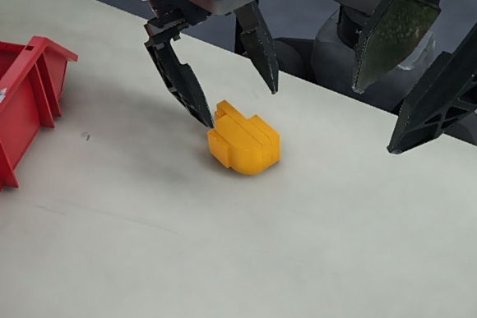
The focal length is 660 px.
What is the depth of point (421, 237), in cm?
52.5
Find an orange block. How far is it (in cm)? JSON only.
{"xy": [245, 145], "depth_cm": 53.3}
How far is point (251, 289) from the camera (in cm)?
48.1
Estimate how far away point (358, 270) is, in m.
0.499
